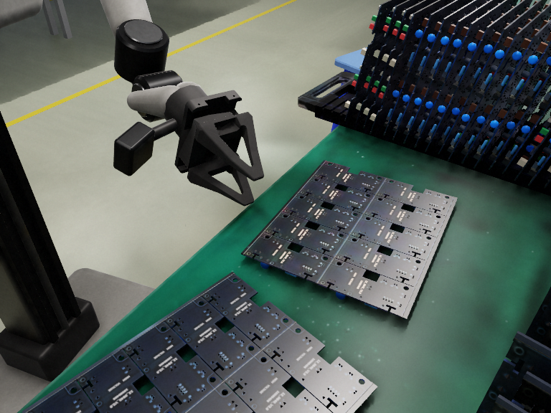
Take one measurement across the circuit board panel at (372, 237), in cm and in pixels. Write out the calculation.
Actual size ≈ 16.9 cm
Endpoints: (286, 203), (431, 261)
Size in pixels = √((431 - 286)² + (261 - 203)²) = 156 px
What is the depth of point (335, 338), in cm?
40.0
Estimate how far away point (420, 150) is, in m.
0.639
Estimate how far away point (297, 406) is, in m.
0.340
